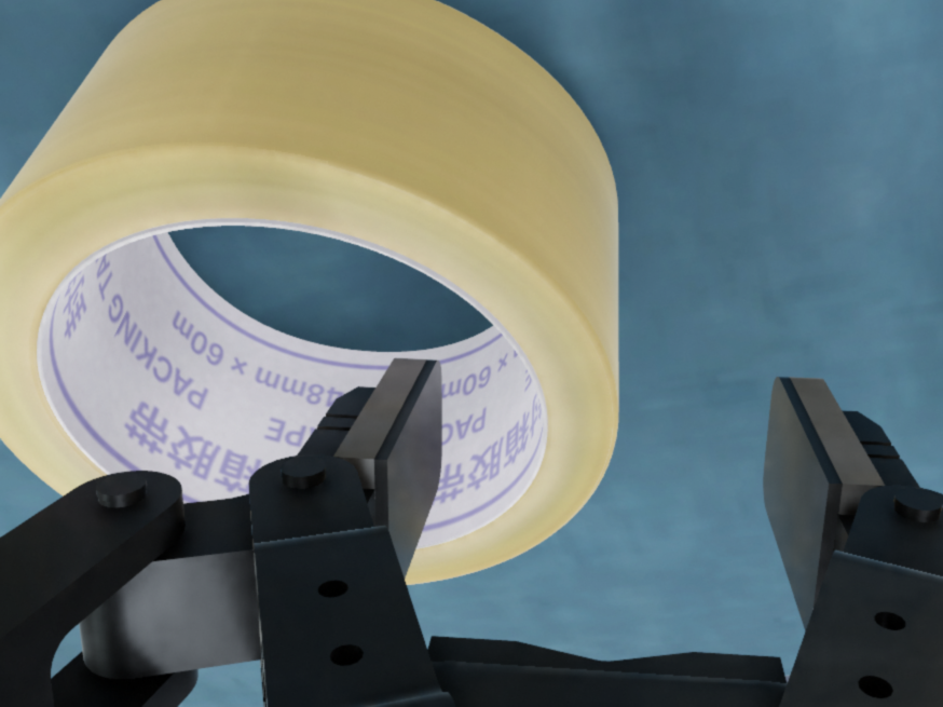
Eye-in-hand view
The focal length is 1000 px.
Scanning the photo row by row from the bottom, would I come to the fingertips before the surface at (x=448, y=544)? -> no
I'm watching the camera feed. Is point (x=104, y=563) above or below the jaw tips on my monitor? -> below
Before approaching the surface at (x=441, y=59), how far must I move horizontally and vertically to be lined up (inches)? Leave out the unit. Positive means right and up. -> -1.0, +2.2
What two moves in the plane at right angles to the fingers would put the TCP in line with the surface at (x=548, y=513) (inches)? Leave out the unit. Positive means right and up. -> -0.4, -0.7
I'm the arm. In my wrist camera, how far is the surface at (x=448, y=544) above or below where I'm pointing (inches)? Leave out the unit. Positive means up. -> -1.1
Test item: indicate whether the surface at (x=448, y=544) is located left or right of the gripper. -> left
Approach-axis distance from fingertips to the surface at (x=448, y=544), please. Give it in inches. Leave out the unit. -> 0.5
